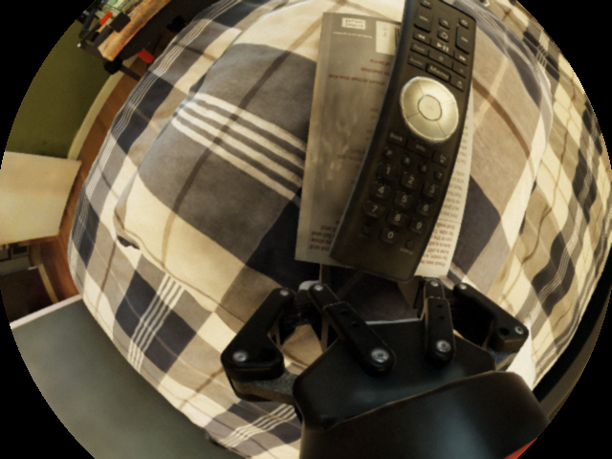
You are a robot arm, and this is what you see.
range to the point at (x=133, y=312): 298 millimeters.
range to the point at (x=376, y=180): 96 millimeters.
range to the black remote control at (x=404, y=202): 95 millimeters.
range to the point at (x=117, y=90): 920 millimeters.
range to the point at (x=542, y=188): 229 millimeters.
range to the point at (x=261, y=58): 126 millimeters.
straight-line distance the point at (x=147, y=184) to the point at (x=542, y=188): 612 millimeters.
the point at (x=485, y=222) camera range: 129 millimeters.
